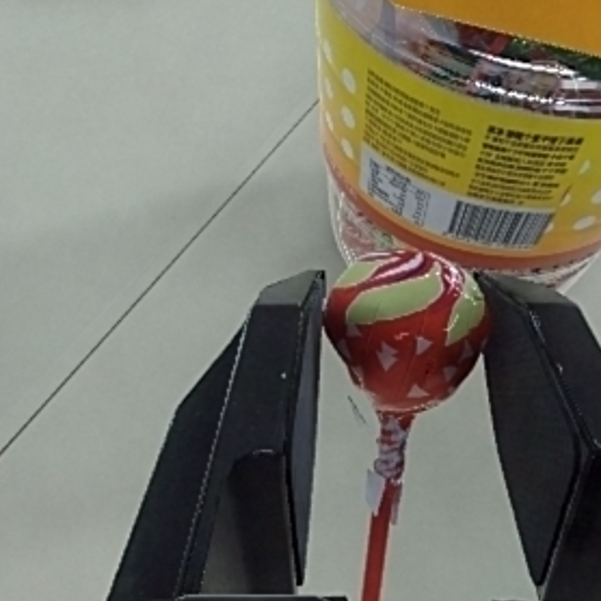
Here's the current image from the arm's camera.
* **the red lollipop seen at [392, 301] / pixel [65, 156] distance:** 12.4 in.
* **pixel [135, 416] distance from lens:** 10.7 in.
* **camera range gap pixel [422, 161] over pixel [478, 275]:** 2.6 in.
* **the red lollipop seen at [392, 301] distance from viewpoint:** 3.2 in.
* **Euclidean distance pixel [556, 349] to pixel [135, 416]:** 9.3 in.
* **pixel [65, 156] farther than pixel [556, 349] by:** 11.0 in.
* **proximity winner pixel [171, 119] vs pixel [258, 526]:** Pixel [258, 526].
